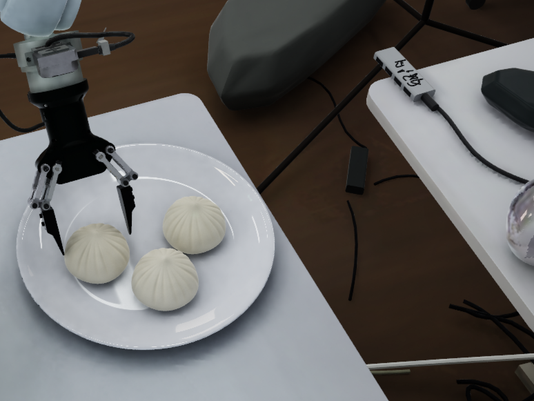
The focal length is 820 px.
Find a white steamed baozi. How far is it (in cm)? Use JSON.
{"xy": [194, 217], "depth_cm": 97.7}
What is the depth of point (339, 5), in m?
2.30
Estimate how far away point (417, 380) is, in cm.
172.2
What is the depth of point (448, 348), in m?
1.77
